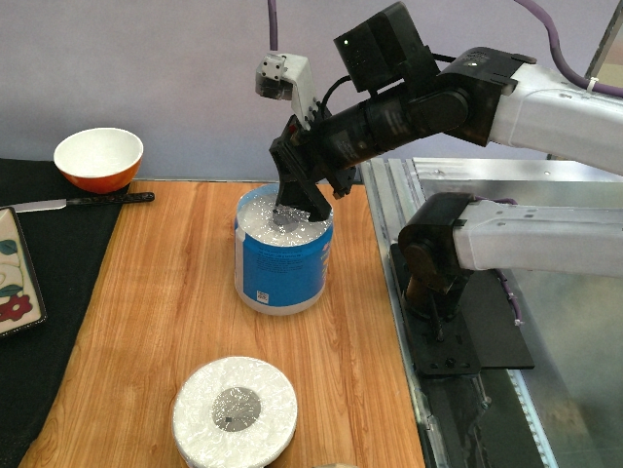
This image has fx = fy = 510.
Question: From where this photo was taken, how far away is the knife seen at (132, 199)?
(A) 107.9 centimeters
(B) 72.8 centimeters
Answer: B

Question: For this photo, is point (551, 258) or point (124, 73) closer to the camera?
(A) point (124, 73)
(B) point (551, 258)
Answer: B

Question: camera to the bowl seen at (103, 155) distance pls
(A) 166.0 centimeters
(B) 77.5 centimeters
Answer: B

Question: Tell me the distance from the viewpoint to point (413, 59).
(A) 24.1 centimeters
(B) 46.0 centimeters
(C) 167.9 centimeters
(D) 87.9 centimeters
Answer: B

